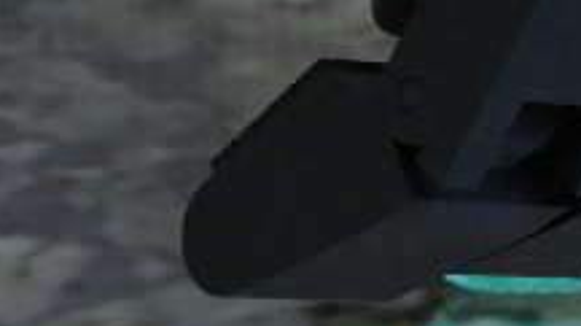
The camera sees the spot at column 47, row 297 at a depth of fifty-eight centimetres.
The spot at column 149, row 224 is at a depth of fifty-nine centimetres.
A straight line from the spot at column 57, row 227 to the spot at column 149, row 224 would be one centimetre long.
